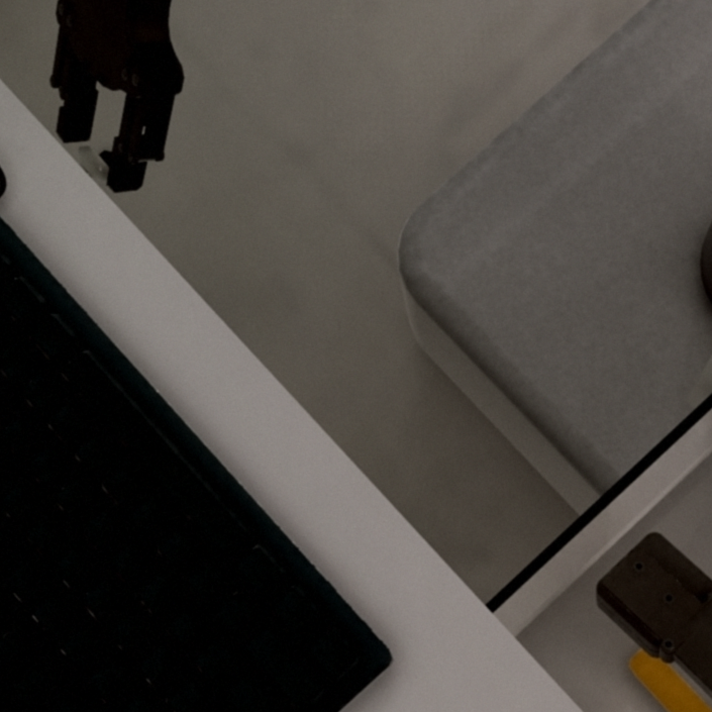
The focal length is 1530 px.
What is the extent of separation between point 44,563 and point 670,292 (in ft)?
2.20

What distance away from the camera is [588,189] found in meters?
1.23

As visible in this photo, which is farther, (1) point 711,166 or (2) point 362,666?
(1) point 711,166

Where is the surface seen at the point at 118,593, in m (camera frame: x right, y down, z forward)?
(-0.102, 0.102, 0.659)

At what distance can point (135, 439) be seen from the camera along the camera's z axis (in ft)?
2.22

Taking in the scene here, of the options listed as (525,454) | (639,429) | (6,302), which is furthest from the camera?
(525,454)

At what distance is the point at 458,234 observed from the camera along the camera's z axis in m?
1.23

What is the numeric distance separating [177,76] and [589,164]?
534 mm

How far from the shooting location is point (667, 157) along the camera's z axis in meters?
1.23

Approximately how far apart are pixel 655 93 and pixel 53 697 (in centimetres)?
78.4

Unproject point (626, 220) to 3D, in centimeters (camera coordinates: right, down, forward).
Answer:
(21.6, -10.8, 121.9)

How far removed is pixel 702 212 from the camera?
1.22 meters

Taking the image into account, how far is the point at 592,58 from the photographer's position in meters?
1.26

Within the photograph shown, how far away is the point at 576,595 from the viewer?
878 millimetres

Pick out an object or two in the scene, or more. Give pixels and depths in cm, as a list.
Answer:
- black keyboard (56, 619): 65.6 cm

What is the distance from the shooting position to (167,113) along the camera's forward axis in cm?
78.6

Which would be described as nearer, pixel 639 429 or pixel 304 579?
pixel 304 579

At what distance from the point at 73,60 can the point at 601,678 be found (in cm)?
45.0
